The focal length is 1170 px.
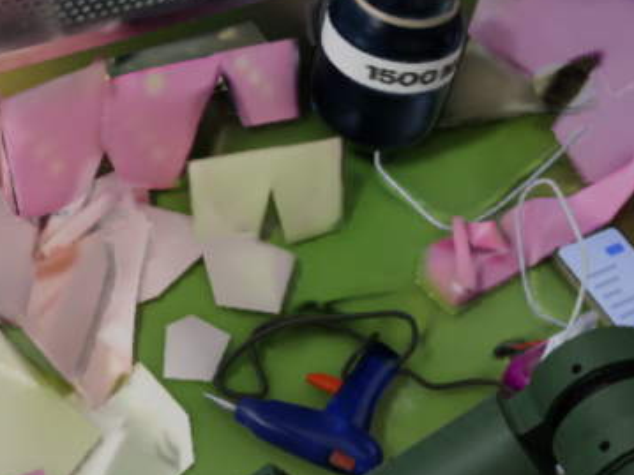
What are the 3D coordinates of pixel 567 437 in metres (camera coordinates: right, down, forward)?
(0.093, 0.074, 0.437)

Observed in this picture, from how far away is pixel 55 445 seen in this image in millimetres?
795

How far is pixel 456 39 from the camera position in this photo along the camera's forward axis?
37.72 inches

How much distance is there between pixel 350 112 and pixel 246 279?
18.7 centimetres

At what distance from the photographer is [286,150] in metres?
0.951

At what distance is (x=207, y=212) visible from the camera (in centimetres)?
92.9

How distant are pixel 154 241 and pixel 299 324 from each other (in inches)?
5.31

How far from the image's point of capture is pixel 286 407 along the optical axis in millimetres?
826

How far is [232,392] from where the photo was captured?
848 millimetres

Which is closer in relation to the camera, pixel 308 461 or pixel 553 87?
pixel 308 461

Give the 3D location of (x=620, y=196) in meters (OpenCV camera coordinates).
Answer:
(0.268, -0.036, 1.032)

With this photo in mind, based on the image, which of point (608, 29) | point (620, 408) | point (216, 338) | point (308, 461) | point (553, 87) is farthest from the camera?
point (608, 29)

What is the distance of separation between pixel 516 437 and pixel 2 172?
21.62 inches

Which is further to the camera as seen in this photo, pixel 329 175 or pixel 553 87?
pixel 553 87

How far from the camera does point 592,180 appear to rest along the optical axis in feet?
3.436

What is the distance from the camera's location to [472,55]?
110.9 cm

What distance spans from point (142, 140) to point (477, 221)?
11.32 inches

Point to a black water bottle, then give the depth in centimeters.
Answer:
(366, 50), 94.7 centimeters
